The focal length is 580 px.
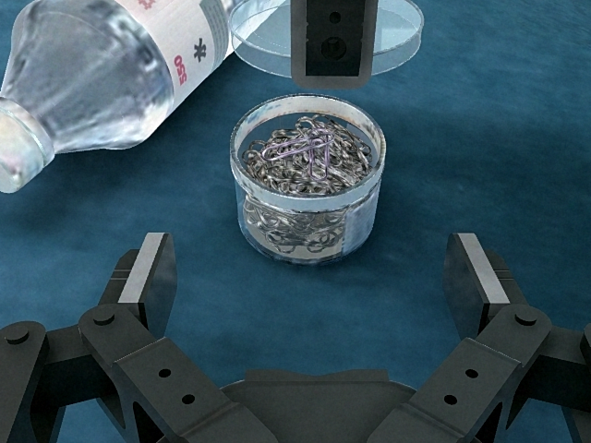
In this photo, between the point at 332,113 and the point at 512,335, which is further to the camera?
the point at 332,113

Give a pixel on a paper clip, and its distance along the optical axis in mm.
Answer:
[352,141], 225 mm

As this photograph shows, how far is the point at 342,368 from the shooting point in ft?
0.656

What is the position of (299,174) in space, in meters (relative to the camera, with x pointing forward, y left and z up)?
(0.228, -0.002, 0.018)

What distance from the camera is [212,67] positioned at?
279mm

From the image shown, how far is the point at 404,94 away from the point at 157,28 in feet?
0.419

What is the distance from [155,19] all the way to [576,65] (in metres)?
0.222

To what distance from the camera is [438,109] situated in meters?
0.289

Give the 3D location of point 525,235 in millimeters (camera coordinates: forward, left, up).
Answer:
(238, -94, -6)

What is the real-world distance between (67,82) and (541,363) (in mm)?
187

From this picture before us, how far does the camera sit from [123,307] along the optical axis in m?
0.143

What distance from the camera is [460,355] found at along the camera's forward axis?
0.398ft

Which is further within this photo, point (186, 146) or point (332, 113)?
point (186, 146)

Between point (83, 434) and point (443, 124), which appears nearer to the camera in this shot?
point (83, 434)

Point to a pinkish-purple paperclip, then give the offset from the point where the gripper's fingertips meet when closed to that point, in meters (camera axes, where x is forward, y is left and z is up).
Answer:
(326, 161), offset (0.026, -0.007, 0.031)

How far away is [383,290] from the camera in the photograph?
0.221m

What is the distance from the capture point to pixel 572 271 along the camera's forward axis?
8.92 inches

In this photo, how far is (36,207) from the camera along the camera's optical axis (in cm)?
24.7

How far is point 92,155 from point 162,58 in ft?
0.198
